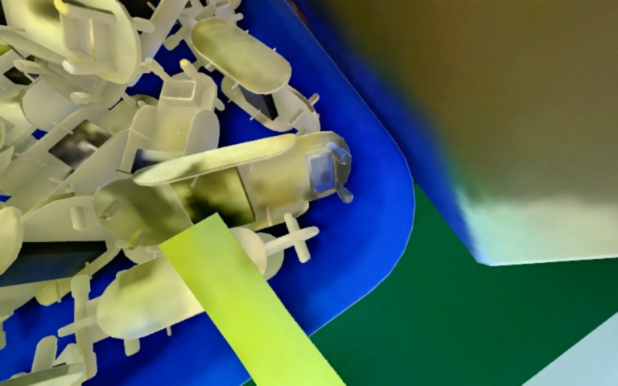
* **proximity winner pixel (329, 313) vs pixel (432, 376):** pixel (329, 313)
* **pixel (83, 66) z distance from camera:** 65 mm
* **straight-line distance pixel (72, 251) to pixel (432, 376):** 948 mm
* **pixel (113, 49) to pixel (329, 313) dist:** 121 mm
